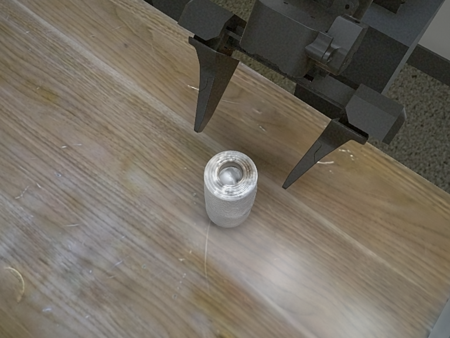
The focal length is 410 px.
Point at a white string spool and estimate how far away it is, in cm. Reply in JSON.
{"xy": [235, 184], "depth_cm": 35.8}
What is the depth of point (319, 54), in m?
0.24
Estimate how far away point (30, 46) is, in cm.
54.4
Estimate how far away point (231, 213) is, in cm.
39.3
